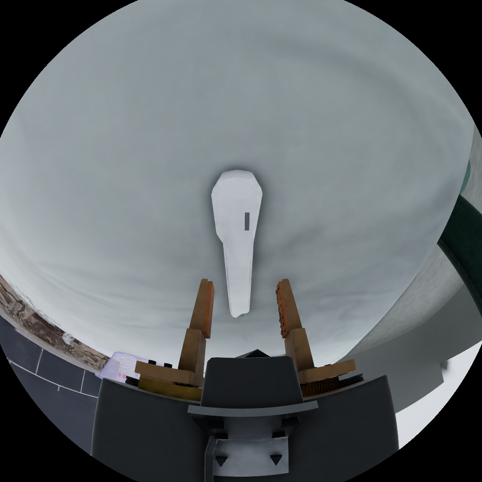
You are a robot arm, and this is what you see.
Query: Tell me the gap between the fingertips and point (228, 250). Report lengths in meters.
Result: About 0.030 meters straight-line.
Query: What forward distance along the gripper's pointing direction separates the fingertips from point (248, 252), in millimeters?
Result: That'd be 6 millimeters.
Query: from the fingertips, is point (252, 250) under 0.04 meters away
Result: yes
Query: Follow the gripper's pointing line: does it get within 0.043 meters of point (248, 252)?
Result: yes
